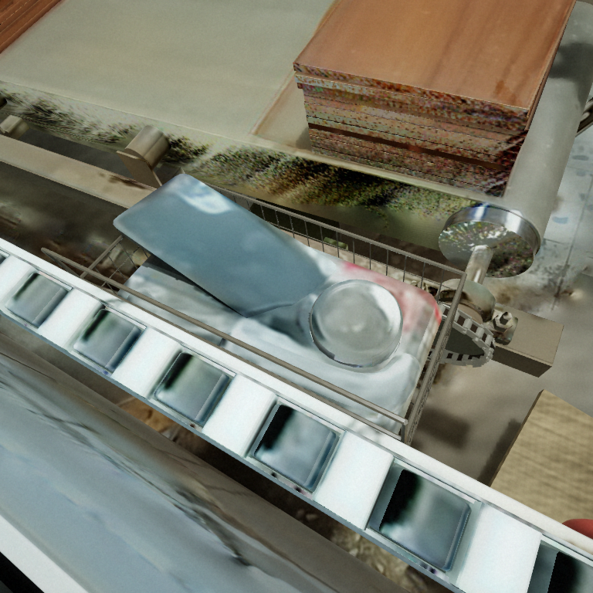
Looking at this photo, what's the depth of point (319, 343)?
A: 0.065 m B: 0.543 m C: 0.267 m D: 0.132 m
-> C
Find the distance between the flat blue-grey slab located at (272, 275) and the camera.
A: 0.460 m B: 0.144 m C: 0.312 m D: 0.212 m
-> C
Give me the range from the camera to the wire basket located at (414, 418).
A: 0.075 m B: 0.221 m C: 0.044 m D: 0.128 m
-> B
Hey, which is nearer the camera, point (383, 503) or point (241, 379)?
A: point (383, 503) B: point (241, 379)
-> A
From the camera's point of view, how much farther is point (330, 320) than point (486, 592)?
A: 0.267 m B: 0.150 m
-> B
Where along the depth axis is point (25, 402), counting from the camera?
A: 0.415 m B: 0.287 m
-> A
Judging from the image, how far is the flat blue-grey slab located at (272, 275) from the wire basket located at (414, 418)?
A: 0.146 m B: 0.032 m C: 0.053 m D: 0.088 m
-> A
